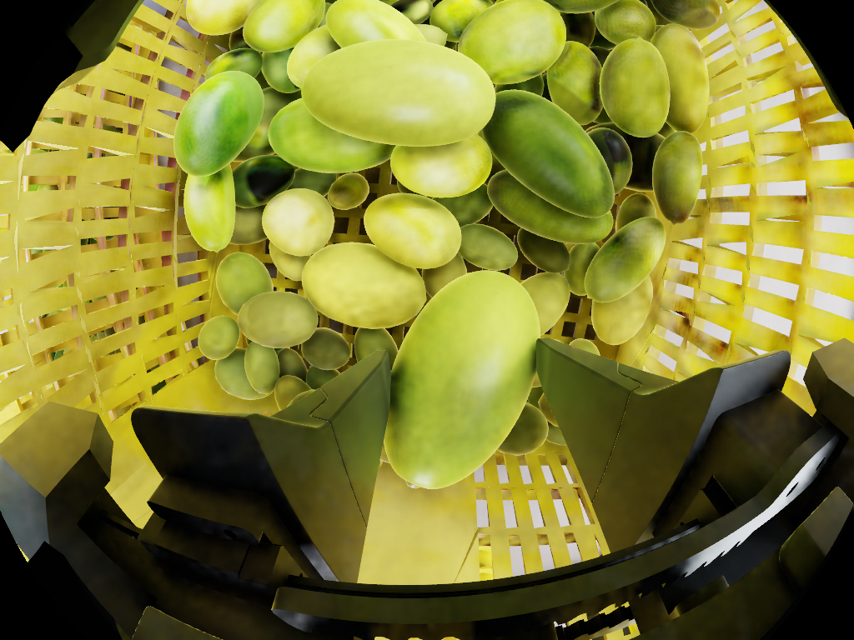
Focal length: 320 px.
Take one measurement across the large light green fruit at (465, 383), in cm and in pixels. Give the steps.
Physical size ≈ 4.6 cm
Opposite edges: (398, 350), (521, 412)
Size in the image = √((521 − 398)² + (412 − 350)²) = 138 px
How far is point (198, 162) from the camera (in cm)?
11.2
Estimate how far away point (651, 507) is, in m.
0.046
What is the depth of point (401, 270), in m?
0.182
